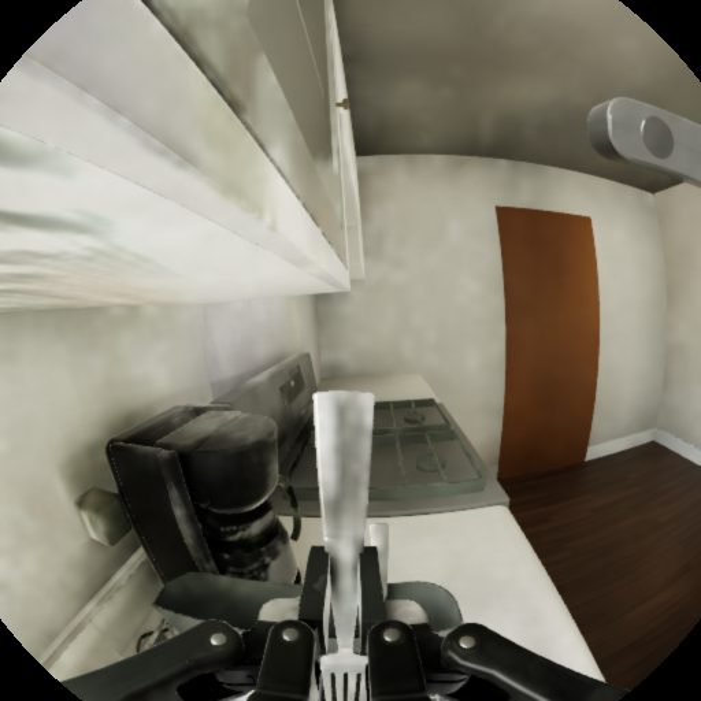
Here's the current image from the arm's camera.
**At what distance from the camera does the black coffee maker seen at [192, 460] appear? (in m) Round it.**
0.27 metres

**Is the tool tip left of the black coffee maker seen at [192, 460]? Return a boolean.**
False

